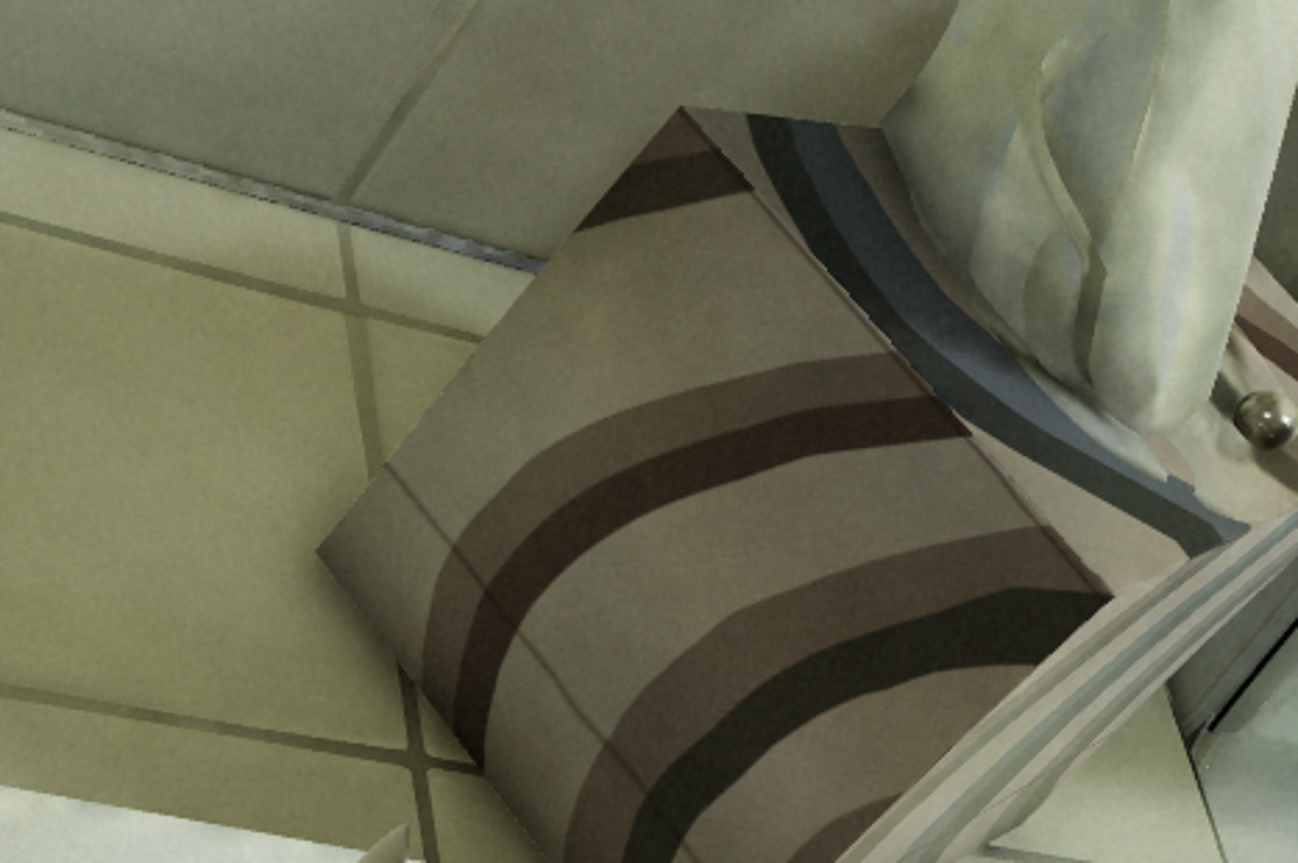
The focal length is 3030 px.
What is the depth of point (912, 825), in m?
0.526
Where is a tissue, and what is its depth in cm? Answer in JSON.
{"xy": [1087, 121], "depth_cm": 47.5}
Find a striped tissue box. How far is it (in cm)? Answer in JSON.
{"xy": [809, 519], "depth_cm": 48.8}
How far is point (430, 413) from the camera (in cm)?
52.8
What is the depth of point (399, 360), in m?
0.600
